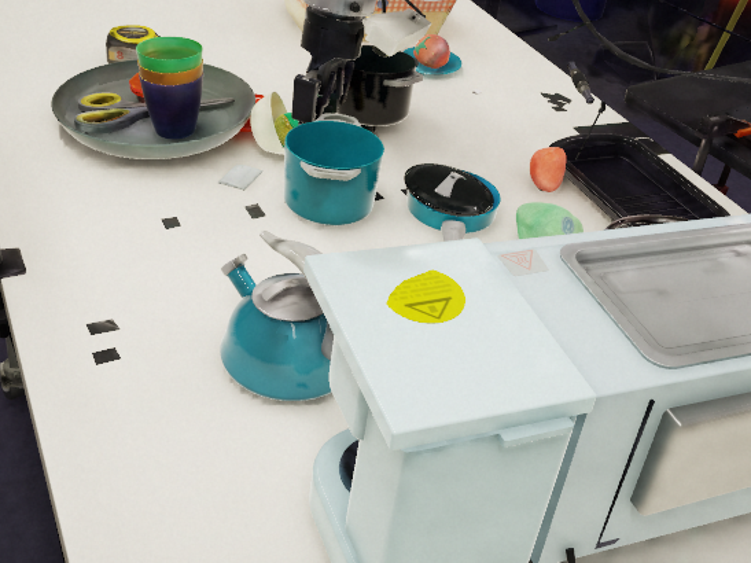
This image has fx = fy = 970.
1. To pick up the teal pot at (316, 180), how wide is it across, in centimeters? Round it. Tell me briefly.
Approximately 11 centimeters.
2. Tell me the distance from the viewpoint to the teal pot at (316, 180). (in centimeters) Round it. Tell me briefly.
108 centimeters, roughly.
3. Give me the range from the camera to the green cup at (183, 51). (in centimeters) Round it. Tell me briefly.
Depth: 120 centimeters.
